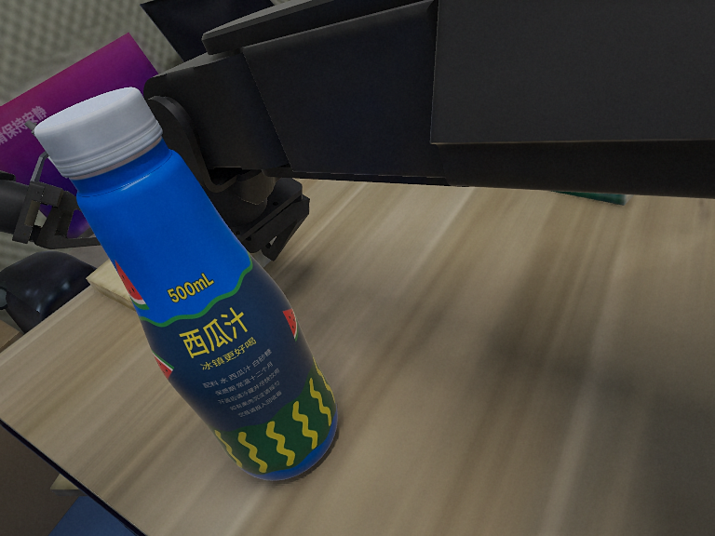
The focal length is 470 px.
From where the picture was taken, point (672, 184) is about 114 mm away.
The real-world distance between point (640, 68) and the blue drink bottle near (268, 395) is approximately 198 mm.
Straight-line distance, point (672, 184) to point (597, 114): 25 mm.
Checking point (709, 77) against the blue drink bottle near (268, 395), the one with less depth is point (709, 77).
